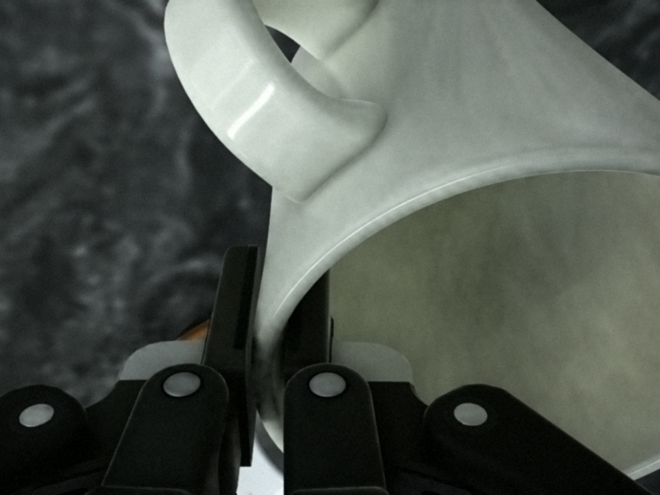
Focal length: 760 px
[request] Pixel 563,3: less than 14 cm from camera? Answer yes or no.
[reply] no
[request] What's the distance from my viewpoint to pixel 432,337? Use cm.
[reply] 18 cm
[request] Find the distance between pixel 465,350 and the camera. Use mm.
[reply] 181 mm
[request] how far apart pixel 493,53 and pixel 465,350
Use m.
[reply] 0.08 m
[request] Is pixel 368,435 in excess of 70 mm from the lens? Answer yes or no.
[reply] yes
